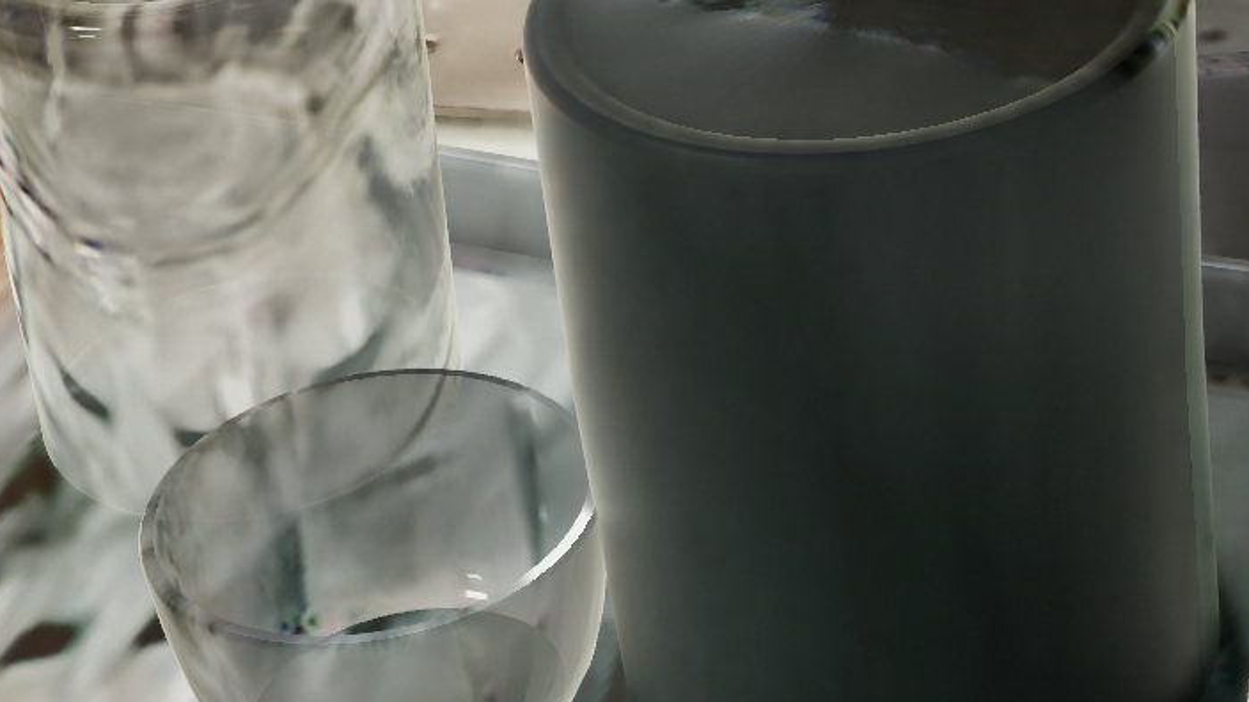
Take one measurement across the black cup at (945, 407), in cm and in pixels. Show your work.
Actual span ≈ 8.3 cm
Opposite edges: (578, 423), (1206, 397)
Apparent span = √((1206 - 578)² + (423 - 397)²) = 629 px
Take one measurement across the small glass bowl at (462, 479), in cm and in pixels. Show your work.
Actual span ≈ 6.1 cm
Opposite edges: (165, 632), (601, 540)
Apparent span = √((601 - 165)² + (632 - 540)²) = 446 px
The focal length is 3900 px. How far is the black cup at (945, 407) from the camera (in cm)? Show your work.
Distance = focal length × actual span / apparent span = 3900 × 8.3 / 629 = 51.5 cm
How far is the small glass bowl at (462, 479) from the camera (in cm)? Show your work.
Distance = focal length × actual span / apparent span = 3900 × 6.1 / 446 = 53.3 cm
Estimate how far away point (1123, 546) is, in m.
0.51
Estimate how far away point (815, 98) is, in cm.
48.4
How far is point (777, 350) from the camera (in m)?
0.49
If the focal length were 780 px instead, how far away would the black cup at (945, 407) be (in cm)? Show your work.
Distance = focal length × actual span / apparent span = 780 × 8.3 / 629 = 10.3 cm
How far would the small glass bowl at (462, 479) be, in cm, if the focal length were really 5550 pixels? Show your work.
Distance = focal length × actual span / apparent span = 5550 × 6.1 / 446 = 75.9 cm
